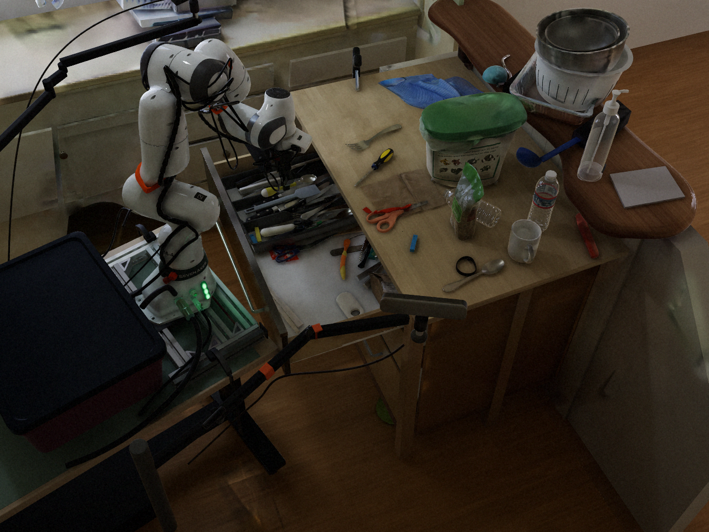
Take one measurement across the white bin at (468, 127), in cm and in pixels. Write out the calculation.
Actual size ≈ 25.7 cm
Edge pixels: (426, 147), (514, 135)
Size in the image = √((514 − 426)² + (147 − 135)²) = 89 px
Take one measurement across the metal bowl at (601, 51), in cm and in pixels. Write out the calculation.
Actual size ≈ 24.9 cm
Edge pixels: (536, 32), (624, 45)
Size in the image = √((624 − 536)² + (45 − 32)²) = 89 px
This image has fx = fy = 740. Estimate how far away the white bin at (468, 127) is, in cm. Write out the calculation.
Depth = focal length × actual size / size in the image = 740 × 25.7 / 89 = 213.7 cm
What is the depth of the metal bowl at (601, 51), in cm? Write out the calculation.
Depth = focal length × actual size / size in the image = 740 × 24.9 / 89 = 207.0 cm
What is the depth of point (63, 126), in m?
2.71
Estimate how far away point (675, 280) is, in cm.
195.9
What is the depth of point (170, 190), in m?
1.81
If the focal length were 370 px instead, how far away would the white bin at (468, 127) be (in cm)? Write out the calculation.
Depth = focal length × actual size / size in the image = 370 × 25.7 / 89 = 106.8 cm
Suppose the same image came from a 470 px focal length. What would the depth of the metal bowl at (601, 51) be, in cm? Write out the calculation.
Depth = focal length × actual size / size in the image = 470 × 24.9 / 89 = 131.5 cm
